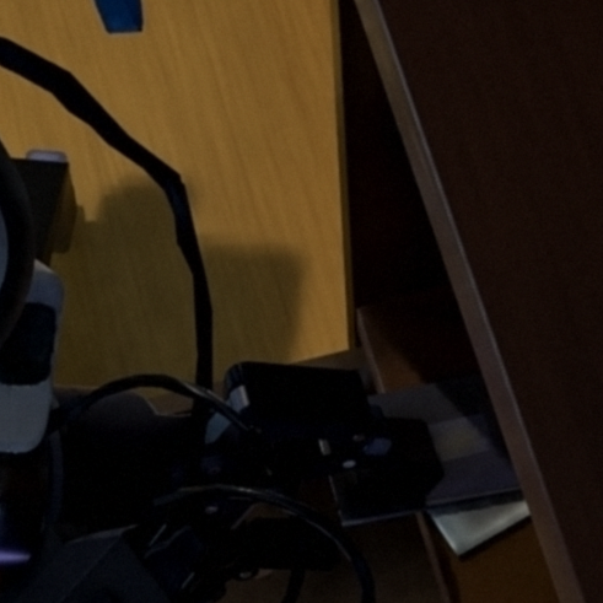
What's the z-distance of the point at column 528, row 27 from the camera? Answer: Roughly 78.9 cm.
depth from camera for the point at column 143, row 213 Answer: Roughly 254.0 cm.
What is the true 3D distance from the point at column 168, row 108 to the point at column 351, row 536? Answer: Roughly 137.3 cm.
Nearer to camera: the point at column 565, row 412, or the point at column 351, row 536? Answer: The point at column 565, row 412.
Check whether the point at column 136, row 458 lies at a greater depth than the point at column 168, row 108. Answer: No.
